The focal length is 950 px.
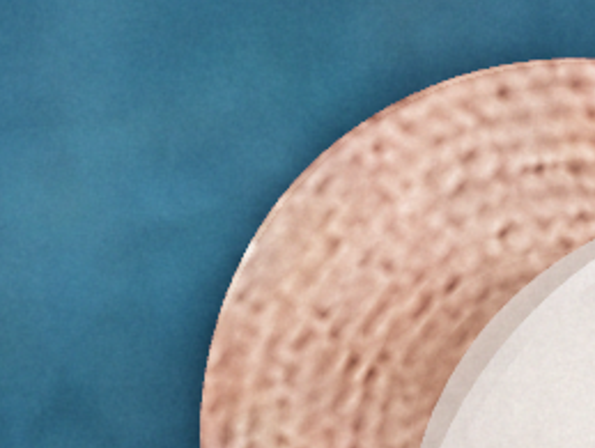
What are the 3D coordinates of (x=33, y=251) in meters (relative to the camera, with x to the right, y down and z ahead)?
(-0.052, 0.006, 0.195)

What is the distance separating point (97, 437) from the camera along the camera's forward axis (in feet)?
0.652

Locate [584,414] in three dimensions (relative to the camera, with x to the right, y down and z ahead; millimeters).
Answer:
(60, 39, 189)

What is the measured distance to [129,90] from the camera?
194 millimetres

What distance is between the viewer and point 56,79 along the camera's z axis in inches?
7.60

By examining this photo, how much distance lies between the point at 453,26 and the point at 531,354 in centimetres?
6.9

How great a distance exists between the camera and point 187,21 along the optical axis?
194 millimetres

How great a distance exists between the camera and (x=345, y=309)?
0.195 m

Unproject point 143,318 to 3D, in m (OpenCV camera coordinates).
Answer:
(-0.031, 0.020, 0.198)

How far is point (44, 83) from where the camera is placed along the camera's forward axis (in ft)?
0.633

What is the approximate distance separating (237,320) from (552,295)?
80 millimetres

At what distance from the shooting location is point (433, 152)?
194 millimetres

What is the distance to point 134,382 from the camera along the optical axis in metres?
0.198

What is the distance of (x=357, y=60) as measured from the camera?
0.197 metres
